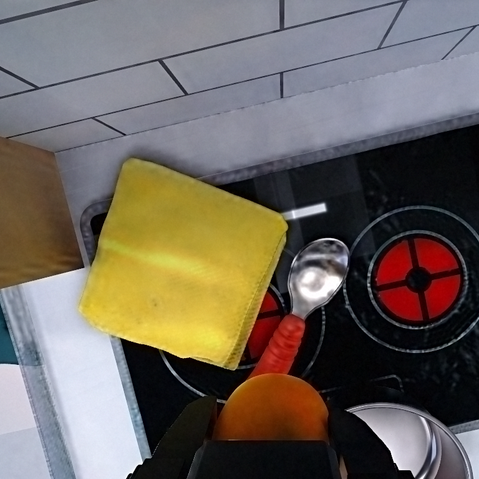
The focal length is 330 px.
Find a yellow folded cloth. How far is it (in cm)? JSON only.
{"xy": [163, 267], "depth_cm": 19.6}
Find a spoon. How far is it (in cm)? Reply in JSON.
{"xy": [330, 268], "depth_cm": 20.0}
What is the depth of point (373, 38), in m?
0.15
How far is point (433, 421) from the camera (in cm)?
17.3
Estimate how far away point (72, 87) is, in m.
0.13
